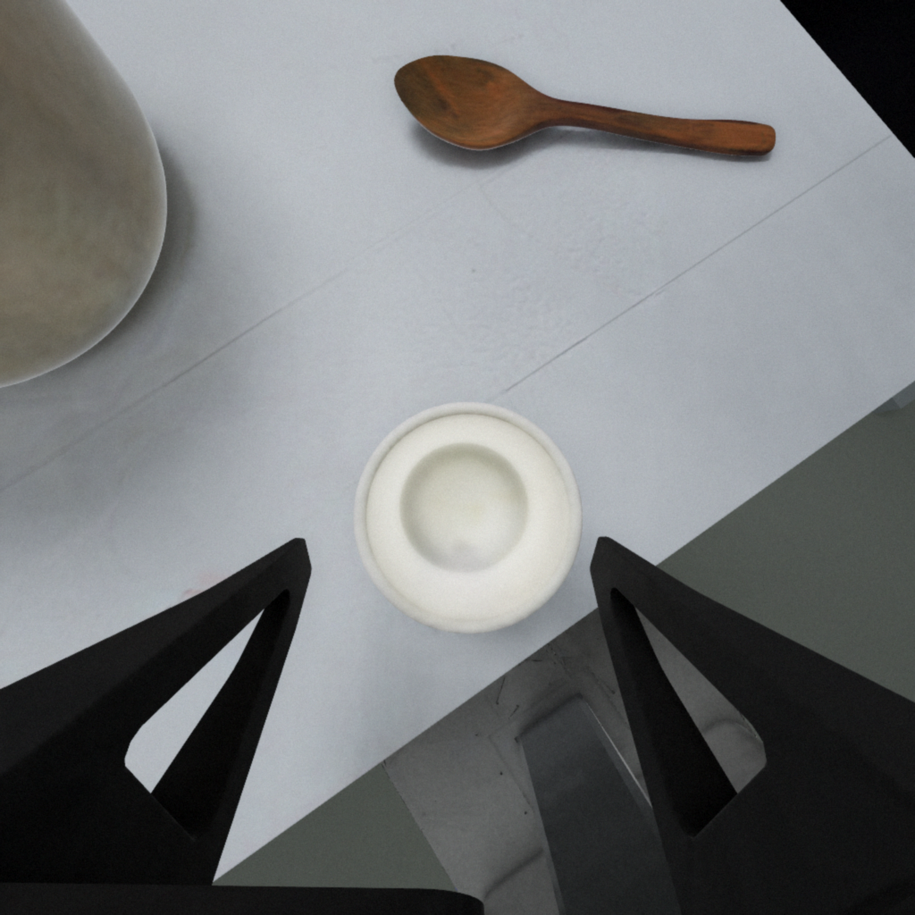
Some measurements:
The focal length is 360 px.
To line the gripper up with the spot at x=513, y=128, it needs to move 3 cm right.
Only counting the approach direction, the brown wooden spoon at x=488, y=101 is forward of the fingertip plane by 16 cm.
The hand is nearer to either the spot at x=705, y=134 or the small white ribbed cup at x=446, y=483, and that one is the small white ribbed cup.
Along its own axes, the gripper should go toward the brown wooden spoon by 2 cm right and 15 cm up.
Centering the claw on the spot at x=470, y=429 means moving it 1 cm right and 3 cm up.
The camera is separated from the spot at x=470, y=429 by 13 cm.
